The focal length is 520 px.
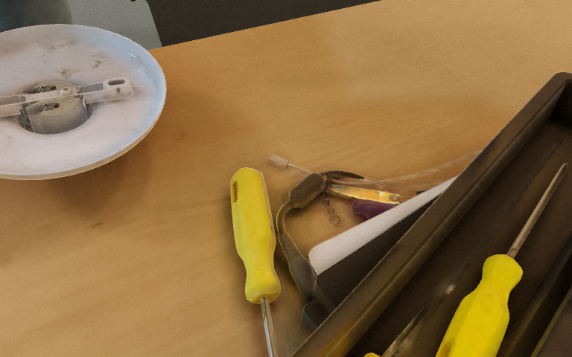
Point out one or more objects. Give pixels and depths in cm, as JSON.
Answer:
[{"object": "yellow screwdriver", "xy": [467, 325], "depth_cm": 24.5}, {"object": "thin translucent strip", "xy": [463, 158], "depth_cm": 37.3}, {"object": "adapter cable", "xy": [305, 285], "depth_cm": 30.7}, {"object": "nail clipper", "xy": [366, 193], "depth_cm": 36.2}]

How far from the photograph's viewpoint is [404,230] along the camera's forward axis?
31.1cm

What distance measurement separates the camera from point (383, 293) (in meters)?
0.241

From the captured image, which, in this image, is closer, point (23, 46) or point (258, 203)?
point (258, 203)

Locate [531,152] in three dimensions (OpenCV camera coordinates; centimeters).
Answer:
(17.0, -1.8, 36.0)

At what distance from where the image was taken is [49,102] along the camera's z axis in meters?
0.328

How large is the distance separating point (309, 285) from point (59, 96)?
0.643 feet

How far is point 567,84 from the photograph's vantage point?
0.372 meters

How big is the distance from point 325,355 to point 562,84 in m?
0.271

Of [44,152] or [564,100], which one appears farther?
[564,100]

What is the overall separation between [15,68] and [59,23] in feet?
2.092

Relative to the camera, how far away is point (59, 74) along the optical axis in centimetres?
35.5

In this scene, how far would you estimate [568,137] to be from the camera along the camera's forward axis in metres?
0.375

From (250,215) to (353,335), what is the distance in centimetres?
10.5

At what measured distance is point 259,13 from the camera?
1861 mm

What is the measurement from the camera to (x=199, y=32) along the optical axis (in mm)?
1740

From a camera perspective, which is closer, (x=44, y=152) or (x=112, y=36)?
(x=44, y=152)

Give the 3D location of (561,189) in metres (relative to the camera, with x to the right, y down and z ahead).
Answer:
(0.179, 0.007, 0.340)
